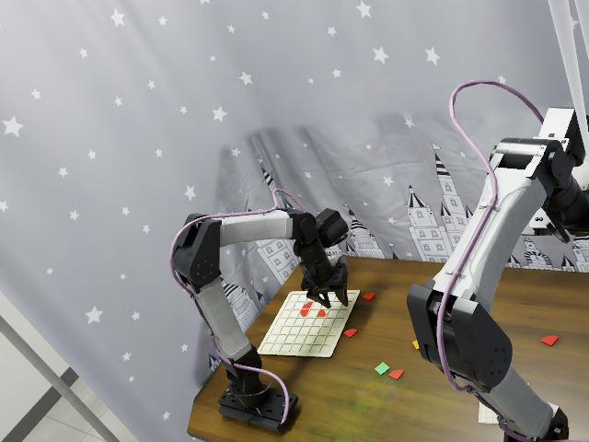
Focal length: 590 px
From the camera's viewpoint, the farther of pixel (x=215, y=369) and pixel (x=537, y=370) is pixel (x=215, y=369).
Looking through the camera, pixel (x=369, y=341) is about 137 centimeters away.
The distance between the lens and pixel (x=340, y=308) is 149 centimeters.
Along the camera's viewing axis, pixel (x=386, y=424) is 117 centimeters out.
